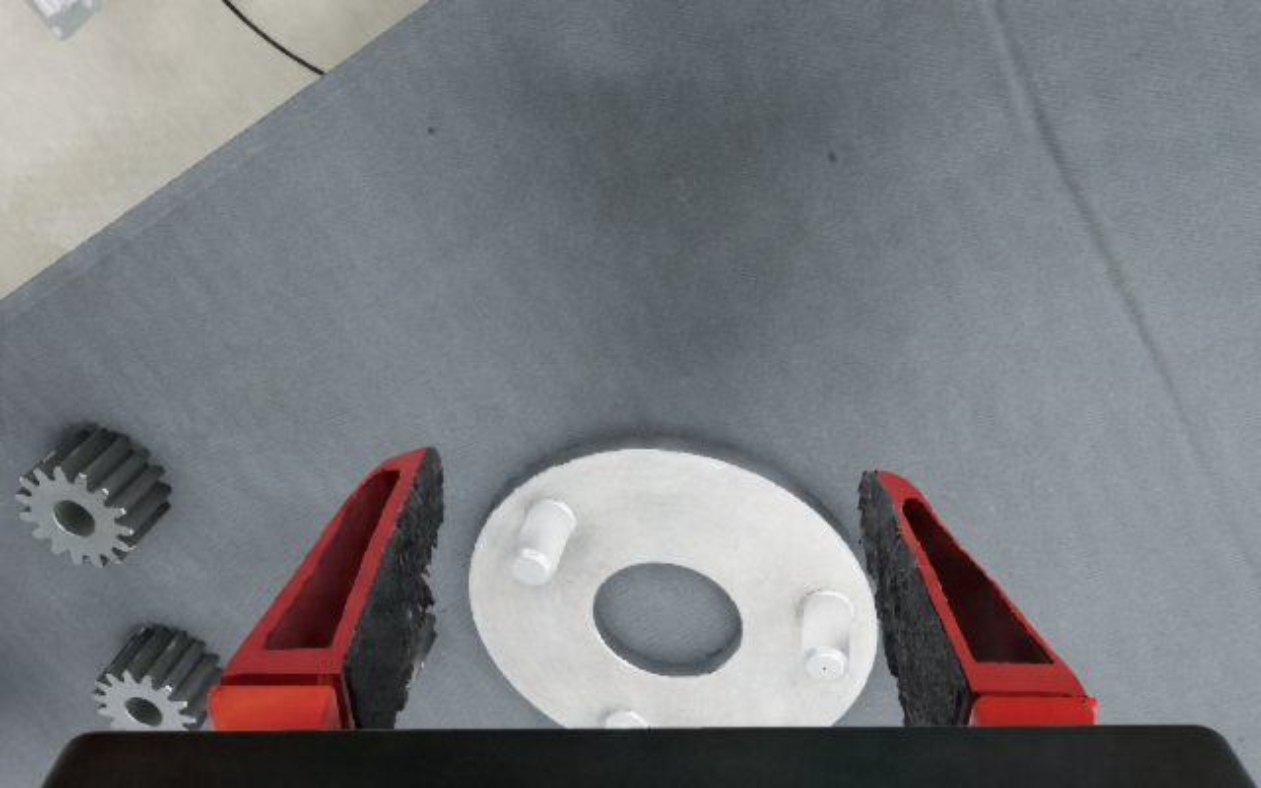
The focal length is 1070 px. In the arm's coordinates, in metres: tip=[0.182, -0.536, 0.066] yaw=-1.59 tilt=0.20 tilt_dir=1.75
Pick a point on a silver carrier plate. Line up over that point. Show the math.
Silver carrier plate: pixel (560, 653)
Where the gripper would land: (731, 202)
Error right in the image ≈ -0.051 m
Error up in the image ≈ -0.167 m
Image right, in the arm's axes = (cos(yaw), sin(yaw)) = (cos(-1.59), sin(-1.59)) = (-0.019, -1.000)
Image up, in the arm's axes = (-sin(yaw), cos(yaw)) = (1.000, -0.019)
Move = error right * image right + error up * image up = -0.051 * (-0.019, -1.000) + (-0.167) * (1.000, -0.019) = (-0.166, 0.054) m
Target = tip + move = (0.182, -0.536) + (-0.166, 0.054) = (0.016, -0.482) m
Distance to move = sqrt((-0.166)^2 + 0.054^2) = 0.175 m
Lined up before moving (within 0.02 m)? 0.175 >= 0.02, so no
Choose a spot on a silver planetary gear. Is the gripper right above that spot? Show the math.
Silver planetary gear: pixel (119, 489)
Where the gripper would land: (731, 202)
Error right in the image ≈ -0.201 m
Error up in the image ≈ -0.111 m
Image right, in the arm's axes = (cos(yaw), sin(yaw)) = (cos(-1.59), sin(-1.59)) = (-0.019, -1.000)
Image up, in the arm's axes = (-sin(yaw), cos(yaw)) = (1.000, -0.019)
Move = error right * image right + error up * image up = -0.201 * (-0.019, -1.000) + (-0.111) * (1.000, -0.019) = (-0.107, 0.203) m
Target = tip + move = (0.182, -0.536) + (-0.107, 0.203) = (0.075, -0.333) m
Distance to move = sqrt((-0.107)^2 + 0.203^2) = 0.229 m
Lined up (within 0.02 m)? 0.229 >= 0.02, so no
